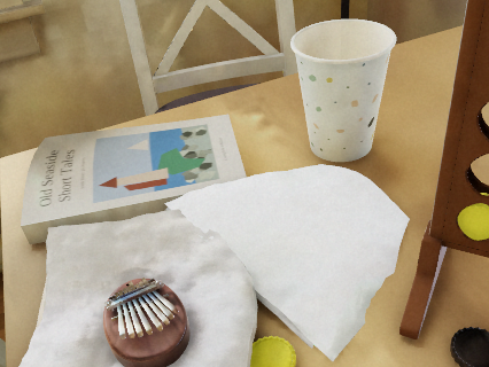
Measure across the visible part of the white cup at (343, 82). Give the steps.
Real size ≈ 13.2 cm
Edges: (343, 19), (343, 161)
Apparent size = 161 − 19 = 142 px
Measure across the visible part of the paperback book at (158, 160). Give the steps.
Real size ≈ 19.8 cm
Edges: (24, 195), (236, 140)
Apparent size = √((236 − 24)² + (195 − 140)²) = 219 px
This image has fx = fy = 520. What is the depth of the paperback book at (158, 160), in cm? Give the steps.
Depth = focal length × real size / apparent size = 520 × 19.8 / 219 = 47.0 cm
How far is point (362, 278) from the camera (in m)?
0.379
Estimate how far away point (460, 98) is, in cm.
27.3
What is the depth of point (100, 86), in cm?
132.9
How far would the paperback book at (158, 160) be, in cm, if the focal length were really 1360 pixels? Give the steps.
Depth = focal length × real size / apparent size = 1360 × 19.8 / 219 = 123.0 cm
